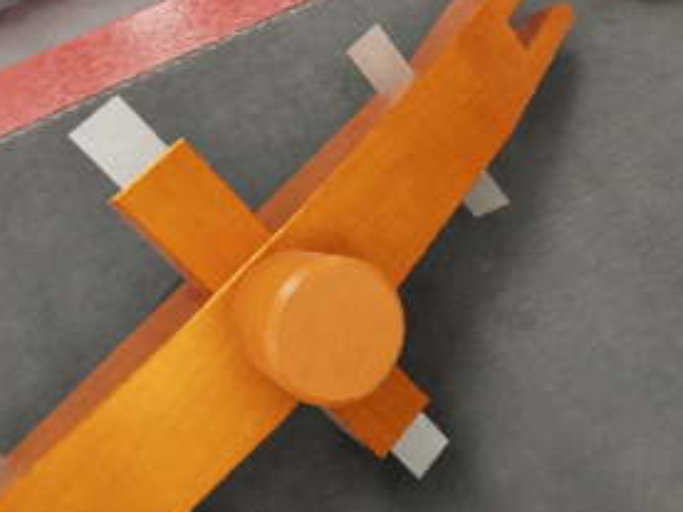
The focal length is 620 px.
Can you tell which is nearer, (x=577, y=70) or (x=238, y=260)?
(x=238, y=260)

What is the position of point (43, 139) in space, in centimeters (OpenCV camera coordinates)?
(-7.8, -3.1, 16.8)

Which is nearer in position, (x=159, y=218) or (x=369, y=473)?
(x=159, y=218)

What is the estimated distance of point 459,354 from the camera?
119 millimetres

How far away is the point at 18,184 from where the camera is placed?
0.528 feet

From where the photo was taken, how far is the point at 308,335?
71 millimetres

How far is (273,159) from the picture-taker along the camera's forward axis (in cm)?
15.0

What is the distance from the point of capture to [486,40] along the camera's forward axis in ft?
0.372

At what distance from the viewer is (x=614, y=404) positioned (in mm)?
109

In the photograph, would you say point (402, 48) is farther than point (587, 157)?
Yes

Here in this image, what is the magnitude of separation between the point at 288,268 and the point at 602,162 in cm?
8.9

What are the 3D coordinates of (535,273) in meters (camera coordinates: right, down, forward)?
(0.040, 0.003, 0.123)

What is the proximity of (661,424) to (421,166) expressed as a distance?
62 millimetres

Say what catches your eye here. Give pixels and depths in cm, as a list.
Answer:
- beam (313, 335): 7.2 cm

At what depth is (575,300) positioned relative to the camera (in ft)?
0.391

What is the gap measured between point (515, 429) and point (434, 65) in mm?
66

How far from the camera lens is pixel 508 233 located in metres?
0.129

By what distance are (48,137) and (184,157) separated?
0.104 metres
